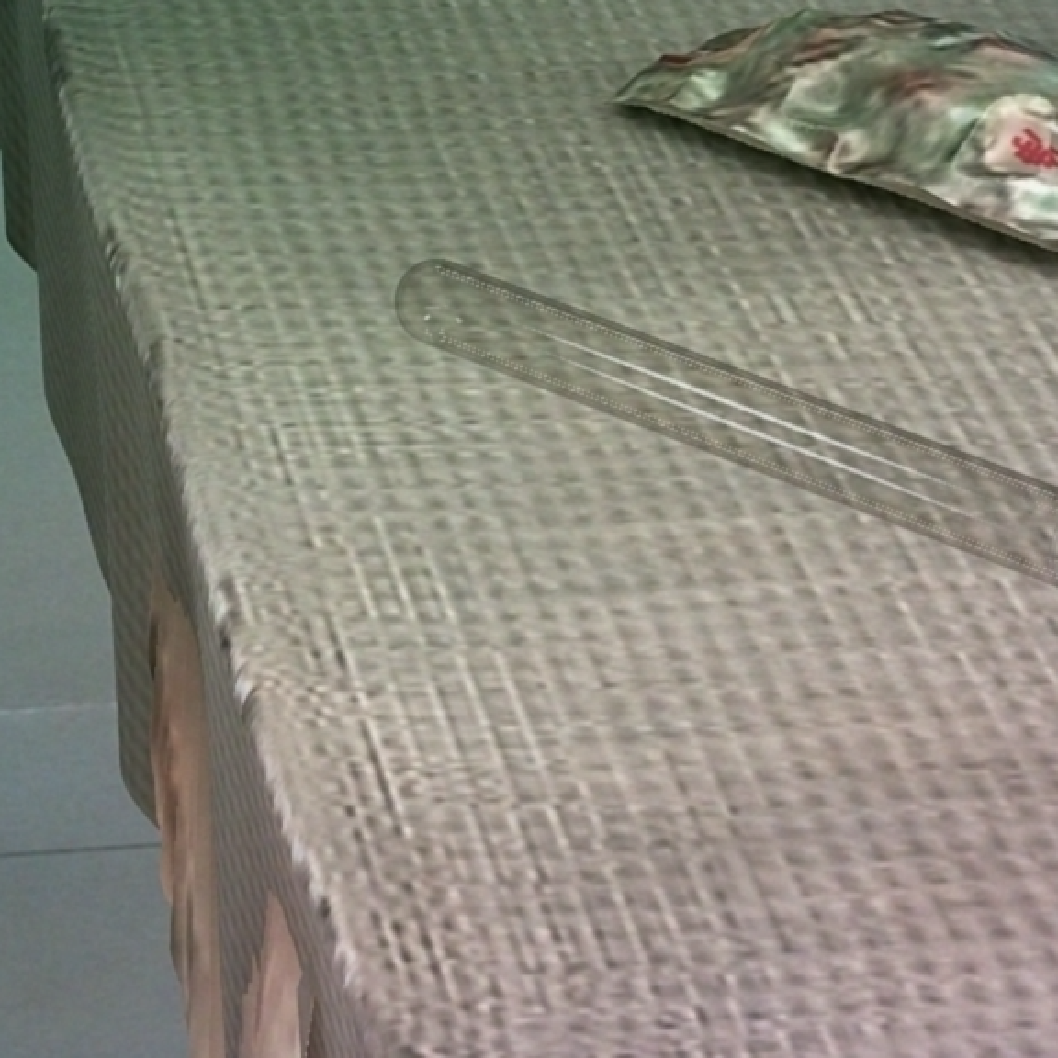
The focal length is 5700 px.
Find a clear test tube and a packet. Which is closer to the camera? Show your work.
Clear test tube: at (752, 417), depth: about 124.4 cm
Packet: at (957, 149), depth: about 139.5 cm
Compare the depths: 124.4 < 139.5
Closer: clear test tube
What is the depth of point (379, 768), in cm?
112.3
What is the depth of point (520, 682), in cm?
115.9
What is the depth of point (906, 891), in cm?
108.0
